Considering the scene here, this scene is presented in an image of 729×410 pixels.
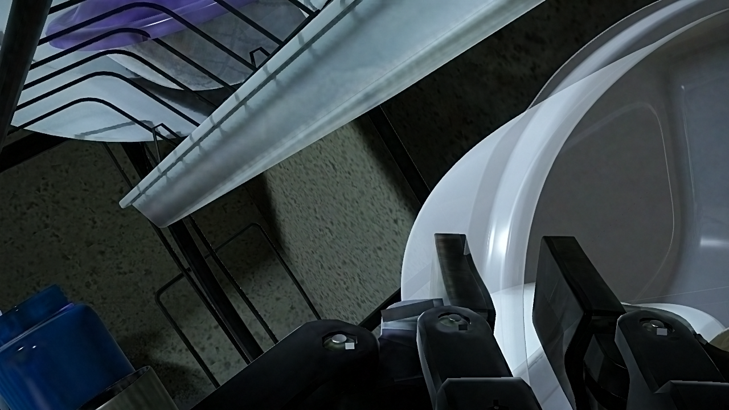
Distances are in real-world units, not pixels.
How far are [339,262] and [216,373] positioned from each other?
190 millimetres

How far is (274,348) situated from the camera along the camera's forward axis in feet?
0.382

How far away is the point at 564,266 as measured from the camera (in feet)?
0.491

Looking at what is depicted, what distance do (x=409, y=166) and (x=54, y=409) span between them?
31.5cm

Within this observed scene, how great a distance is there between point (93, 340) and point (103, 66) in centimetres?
25.6

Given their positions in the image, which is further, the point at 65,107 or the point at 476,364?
the point at 65,107

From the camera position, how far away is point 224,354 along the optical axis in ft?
2.902

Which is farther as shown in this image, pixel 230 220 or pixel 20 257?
pixel 230 220

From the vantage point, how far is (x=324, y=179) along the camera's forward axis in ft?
2.527

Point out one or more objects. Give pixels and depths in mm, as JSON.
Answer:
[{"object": "black rack", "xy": [320, 66], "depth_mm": 246}]

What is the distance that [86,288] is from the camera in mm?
836

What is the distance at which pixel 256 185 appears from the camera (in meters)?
0.903

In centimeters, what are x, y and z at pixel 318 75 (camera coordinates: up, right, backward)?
(4.1, -1.5, -25.0)

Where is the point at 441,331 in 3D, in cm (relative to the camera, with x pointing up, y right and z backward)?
(-1.9, 1.2, -12.0)

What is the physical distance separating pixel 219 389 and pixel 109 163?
2.664 ft

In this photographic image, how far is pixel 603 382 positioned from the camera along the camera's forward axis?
12.8 cm

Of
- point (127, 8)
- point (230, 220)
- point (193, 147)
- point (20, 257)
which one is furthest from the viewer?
point (230, 220)

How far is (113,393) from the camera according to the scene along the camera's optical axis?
23.13 inches
